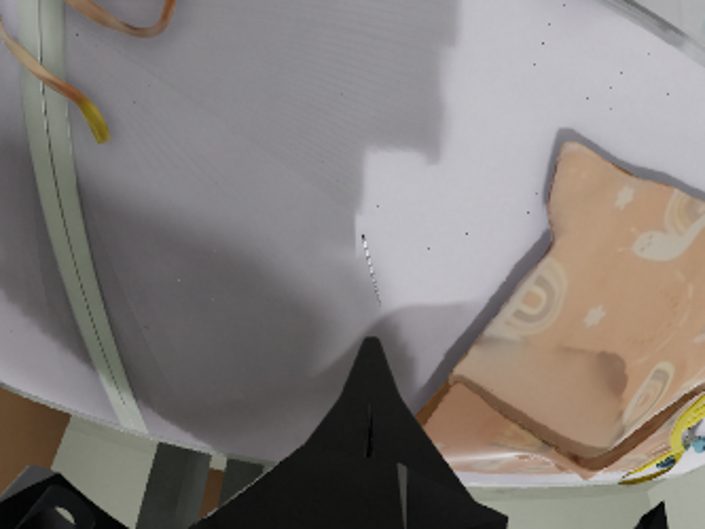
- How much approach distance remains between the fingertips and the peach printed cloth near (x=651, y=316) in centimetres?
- To be level with the peach printed cloth near (x=651, y=316), the gripper must still advance 2.3 centimetres.
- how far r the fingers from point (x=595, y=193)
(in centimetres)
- Point (x=595, y=193) sits 9.4 centimetres from the gripper's fingertips.
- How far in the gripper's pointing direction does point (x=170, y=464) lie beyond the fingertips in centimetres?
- Projected onto the approach axis, the distance from the fingertips to point (x=170, y=464) comes to 8.5 centimetres.
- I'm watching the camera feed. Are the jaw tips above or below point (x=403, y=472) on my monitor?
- The jaw tips appear above point (x=403, y=472) in the image.
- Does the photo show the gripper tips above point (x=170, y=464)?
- Yes.
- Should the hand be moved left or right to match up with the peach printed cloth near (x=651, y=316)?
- Aligning the TCP with the peach printed cloth near (x=651, y=316) requires a shift to the right.
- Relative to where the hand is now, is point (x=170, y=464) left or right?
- The lateral correction needed for point (x=170, y=464) is to the left.
